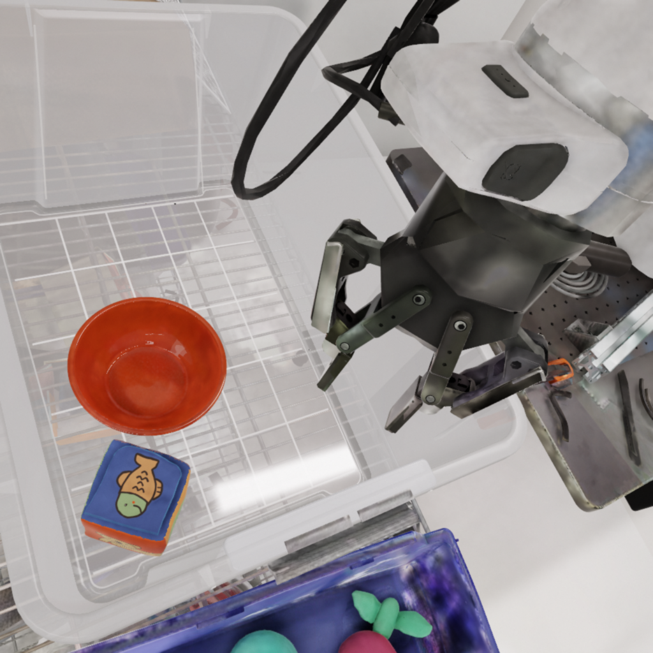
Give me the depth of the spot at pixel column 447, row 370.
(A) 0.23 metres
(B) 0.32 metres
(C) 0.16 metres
B

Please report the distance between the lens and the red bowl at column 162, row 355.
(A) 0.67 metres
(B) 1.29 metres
A

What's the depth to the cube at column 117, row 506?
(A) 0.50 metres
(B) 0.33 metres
A

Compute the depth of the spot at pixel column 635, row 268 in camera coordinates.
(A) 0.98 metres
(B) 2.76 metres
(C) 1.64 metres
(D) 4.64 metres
A

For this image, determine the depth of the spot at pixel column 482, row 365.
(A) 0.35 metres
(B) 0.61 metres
A

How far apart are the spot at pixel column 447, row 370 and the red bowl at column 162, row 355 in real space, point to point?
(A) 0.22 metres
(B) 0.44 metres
B

